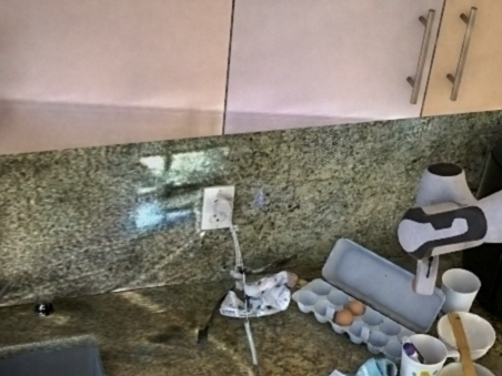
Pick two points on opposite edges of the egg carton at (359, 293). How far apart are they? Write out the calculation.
Actual size ≈ 28.6 cm
Edge pixels: (322, 272), (426, 332)
Apparent size = √((426 - 322)² + (332 - 272)²) = 120 px
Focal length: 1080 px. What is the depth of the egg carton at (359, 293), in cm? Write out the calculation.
Depth = focal length × actual size / apparent size = 1080 × 28.6 / 120 = 257.4 cm
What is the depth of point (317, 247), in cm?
253.9
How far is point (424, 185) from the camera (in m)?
2.123
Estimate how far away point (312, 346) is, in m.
2.355
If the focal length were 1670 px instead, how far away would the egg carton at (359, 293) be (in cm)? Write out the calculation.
Depth = focal length × actual size / apparent size = 1670 × 28.6 / 120 = 398.0 cm
